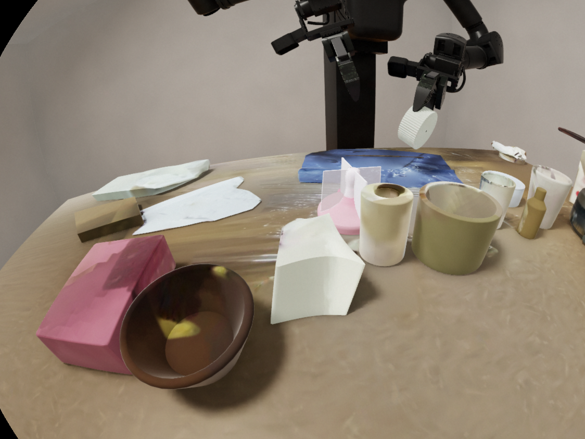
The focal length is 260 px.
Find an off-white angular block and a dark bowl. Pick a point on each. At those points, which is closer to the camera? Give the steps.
Off-white angular block: pixel (328, 286), depth ≈ 20.8 cm
Dark bowl: pixel (181, 349), depth ≈ 17.0 cm
Comparison: 17.0 < 20.8
Closer to the camera: dark bowl
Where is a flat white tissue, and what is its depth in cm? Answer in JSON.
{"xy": [177, 215], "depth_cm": 37.7}
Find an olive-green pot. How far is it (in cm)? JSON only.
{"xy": [452, 247], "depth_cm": 22.9}
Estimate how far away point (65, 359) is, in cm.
13.1
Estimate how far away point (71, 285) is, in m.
0.17
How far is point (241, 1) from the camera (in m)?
0.37
